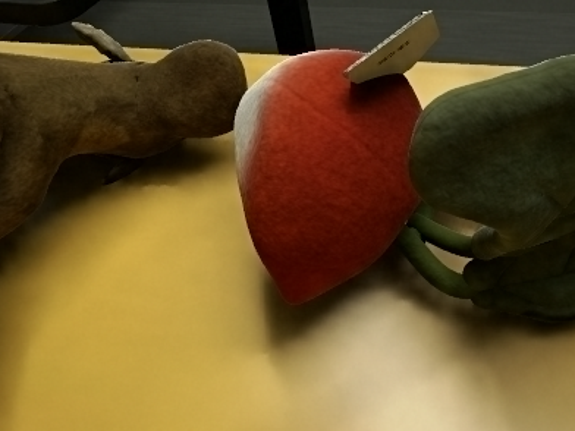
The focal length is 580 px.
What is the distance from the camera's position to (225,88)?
256mm

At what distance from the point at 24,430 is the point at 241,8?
2.019 metres

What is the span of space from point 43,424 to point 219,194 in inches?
4.44

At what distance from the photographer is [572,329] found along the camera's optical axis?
186mm

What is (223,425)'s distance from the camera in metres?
0.190

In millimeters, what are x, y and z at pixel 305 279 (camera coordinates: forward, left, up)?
(183, -6, -20)

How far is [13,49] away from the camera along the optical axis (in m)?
0.403

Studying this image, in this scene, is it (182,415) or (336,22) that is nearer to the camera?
(182,415)

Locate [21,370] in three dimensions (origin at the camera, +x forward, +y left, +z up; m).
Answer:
(0.222, 0.094, -0.055)

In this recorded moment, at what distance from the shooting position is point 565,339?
18.4 centimetres

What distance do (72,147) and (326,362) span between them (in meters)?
0.137

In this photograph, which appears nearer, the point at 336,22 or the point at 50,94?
the point at 50,94

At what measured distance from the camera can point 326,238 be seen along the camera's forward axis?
0.574ft

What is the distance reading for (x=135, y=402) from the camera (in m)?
0.203

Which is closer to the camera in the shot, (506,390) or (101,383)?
(506,390)

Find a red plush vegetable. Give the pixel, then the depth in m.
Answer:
(333, 119), 0.173 m

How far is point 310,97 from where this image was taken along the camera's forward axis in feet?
0.574

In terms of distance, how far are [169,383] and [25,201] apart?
0.092 meters
